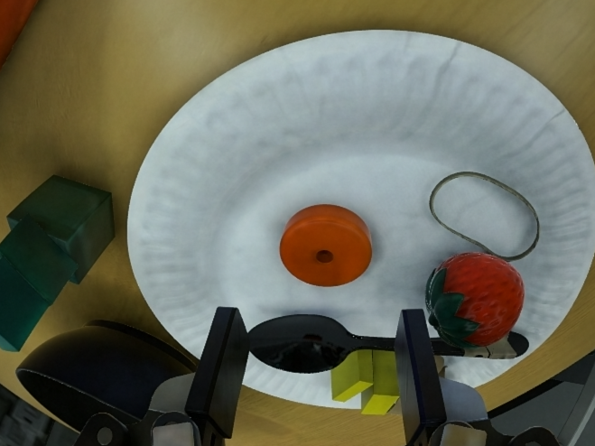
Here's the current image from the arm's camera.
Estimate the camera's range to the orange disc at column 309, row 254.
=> About 5.0 inches.
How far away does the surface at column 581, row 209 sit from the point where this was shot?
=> The camera is 4.1 inches from the surface at column 581, row 209.
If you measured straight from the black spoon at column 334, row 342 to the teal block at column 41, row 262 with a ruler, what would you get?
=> Looks like 5.2 inches.
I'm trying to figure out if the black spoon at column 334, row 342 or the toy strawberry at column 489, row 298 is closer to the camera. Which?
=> The toy strawberry is the nearer one.
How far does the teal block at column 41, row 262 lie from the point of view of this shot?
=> Its depth is about 4.0 inches.
